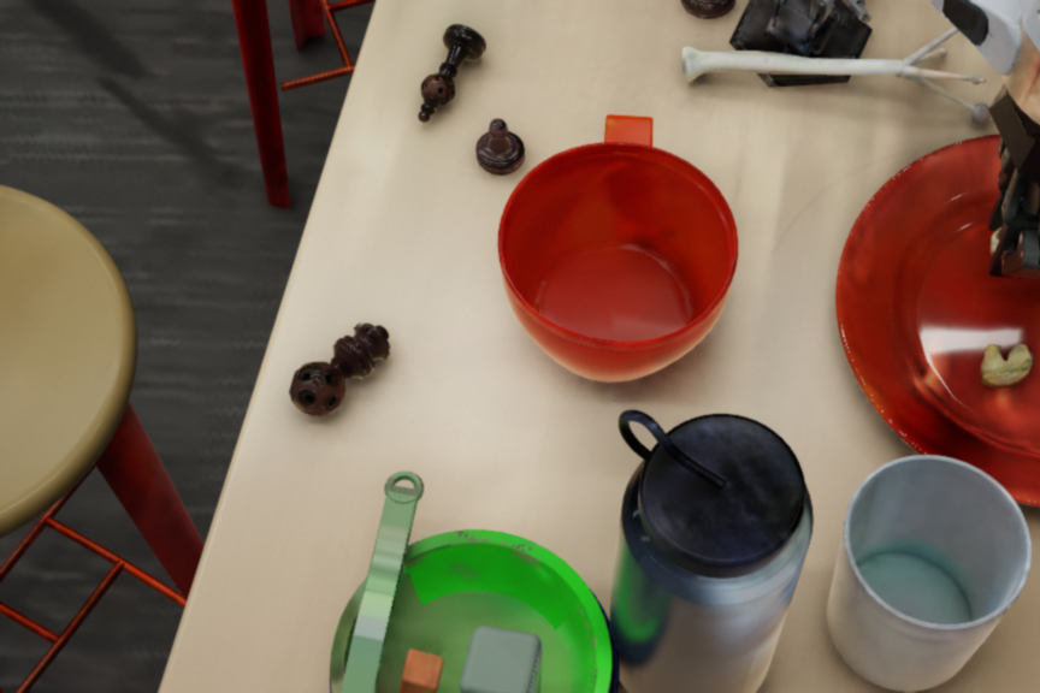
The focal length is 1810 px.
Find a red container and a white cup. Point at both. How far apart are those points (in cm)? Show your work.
Red container: pixel (632, 235), depth ≈ 111.6 cm
White cup: pixel (946, 544), depth ≈ 99.4 cm
Gap in the image plane ≈ 24.6 cm
Depth gap = 111.6 − 99.4 = 12.2 cm
Total distance = √(gap in the image plane² + depth gap²) = √(24.6² + 12.2²) = 27.5 cm
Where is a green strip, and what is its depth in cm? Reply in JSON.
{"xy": [382, 602], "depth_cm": 93.0}
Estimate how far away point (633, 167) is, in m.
1.07
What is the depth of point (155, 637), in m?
2.02
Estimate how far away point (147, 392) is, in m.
2.16
